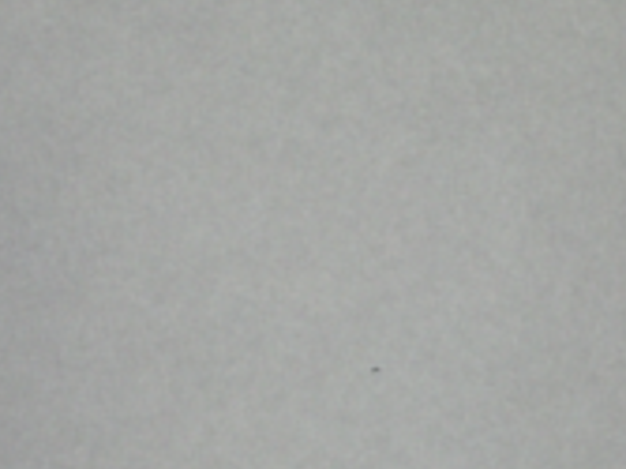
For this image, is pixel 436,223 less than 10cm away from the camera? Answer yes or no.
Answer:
no
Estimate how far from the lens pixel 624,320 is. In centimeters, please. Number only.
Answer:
27.8
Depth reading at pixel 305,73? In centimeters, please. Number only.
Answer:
27.8
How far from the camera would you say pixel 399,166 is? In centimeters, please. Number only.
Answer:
27.8
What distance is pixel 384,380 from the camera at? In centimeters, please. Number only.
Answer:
28.4
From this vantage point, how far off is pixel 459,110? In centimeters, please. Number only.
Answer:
27.6
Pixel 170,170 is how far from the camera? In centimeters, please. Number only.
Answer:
28.2
